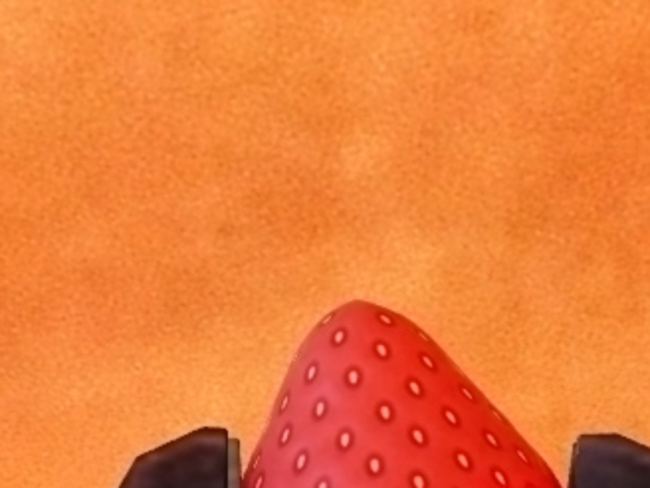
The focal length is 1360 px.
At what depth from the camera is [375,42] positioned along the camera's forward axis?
0.184m

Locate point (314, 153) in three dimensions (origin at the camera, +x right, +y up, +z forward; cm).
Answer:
(-0.1, 1.3, 19.2)

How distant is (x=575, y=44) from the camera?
0.184 meters

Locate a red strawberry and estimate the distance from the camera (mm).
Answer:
(349,467), 133 mm

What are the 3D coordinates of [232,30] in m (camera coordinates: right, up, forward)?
(-0.012, 0.028, 0.183)

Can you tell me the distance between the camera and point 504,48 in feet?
0.604

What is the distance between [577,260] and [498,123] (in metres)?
0.026

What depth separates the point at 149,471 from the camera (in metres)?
0.140

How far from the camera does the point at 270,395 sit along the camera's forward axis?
0.701 feet

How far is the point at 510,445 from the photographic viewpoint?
0.456ft

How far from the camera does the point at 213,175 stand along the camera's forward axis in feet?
0.637

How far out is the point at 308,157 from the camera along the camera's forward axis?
0.632ft
